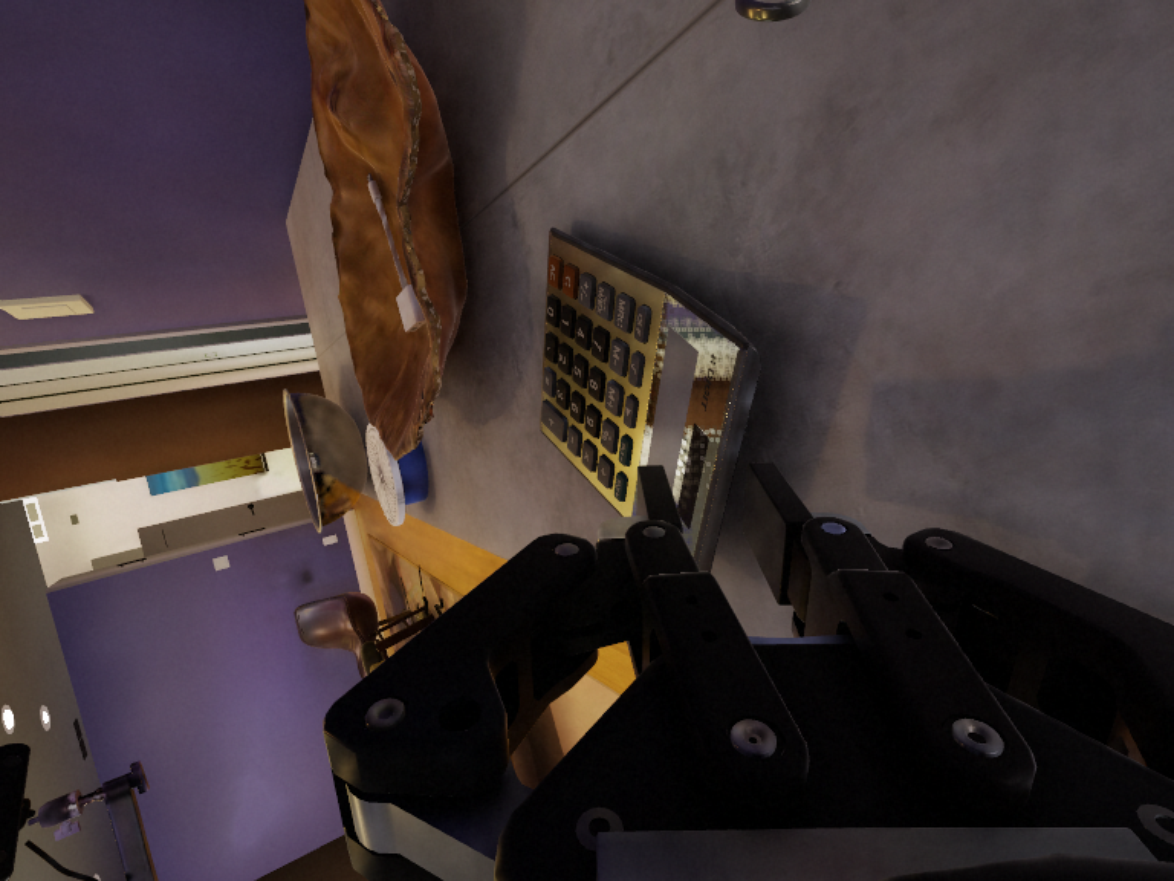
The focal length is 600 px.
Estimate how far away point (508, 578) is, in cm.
10.8
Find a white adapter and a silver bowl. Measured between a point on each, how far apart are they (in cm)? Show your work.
White adapter: pixel (407, 303), depth: about 42.9 cm
Silver bowl: pixel (341, 474), depth: about 76.2 cm
Offset across the image: about 23.0 cm
Depth offset = 76.2 - 42.9 = 33.3 cm
Straight-line distance = sqrt(offset across the image^2 + depth offset^2) = sqrt(23.0^2 + 33.3^2) = 40.5 cm
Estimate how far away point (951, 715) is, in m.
0.072
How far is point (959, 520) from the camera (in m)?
0.149
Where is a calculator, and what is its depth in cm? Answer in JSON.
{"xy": [618, 358], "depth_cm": 23.1}
